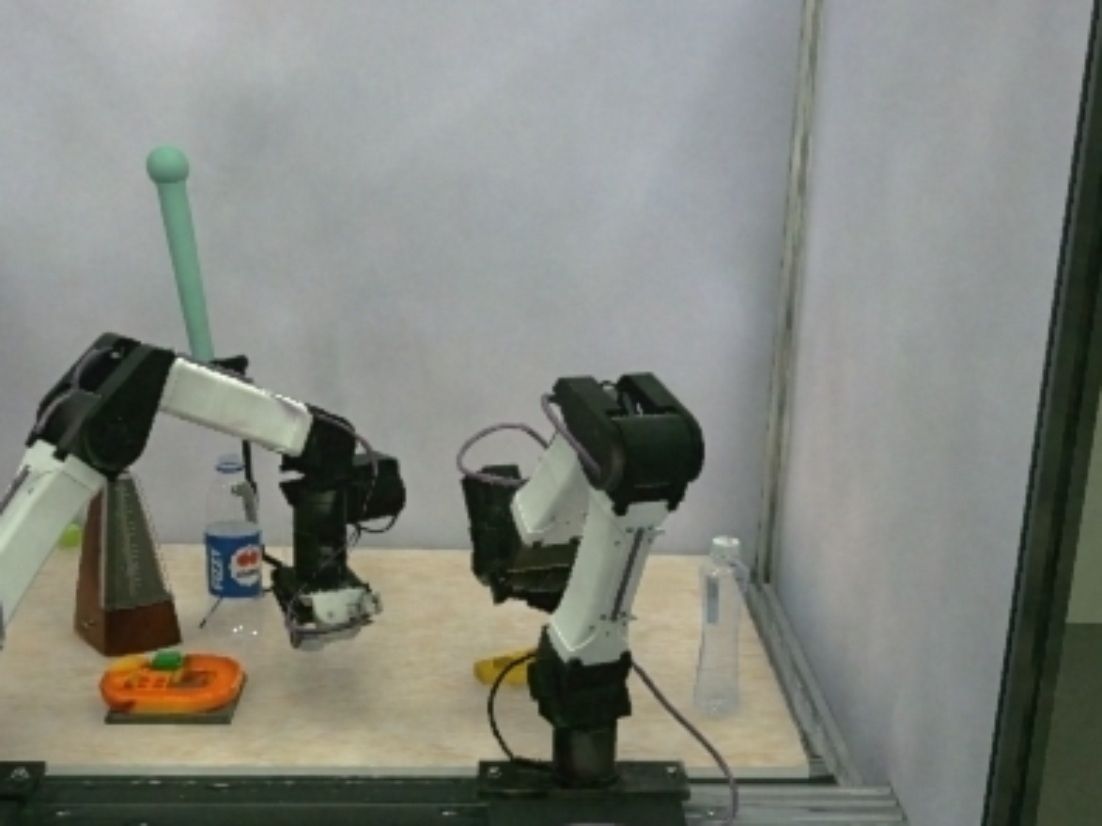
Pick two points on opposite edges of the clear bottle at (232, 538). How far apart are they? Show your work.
Actual size: about 22.2 cm
Edge pixels: (229, 454), (236, 645)
Size in pixels = sqrt((236 - 229)^2 + (645 - 454)^2) = 191 px
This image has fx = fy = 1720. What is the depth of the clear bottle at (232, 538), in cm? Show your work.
Depth = focal length * actual size / size in pixels = 1720 * 22.2 / 191 = 199.9 cm
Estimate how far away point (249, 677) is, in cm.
193.2
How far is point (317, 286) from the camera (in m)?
2.242
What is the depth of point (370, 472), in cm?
185.4
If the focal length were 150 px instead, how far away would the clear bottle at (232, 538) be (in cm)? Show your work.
Depth = focal length * actual size / size in pixels = 150 * 22.2 / 191 = 17.4 cm
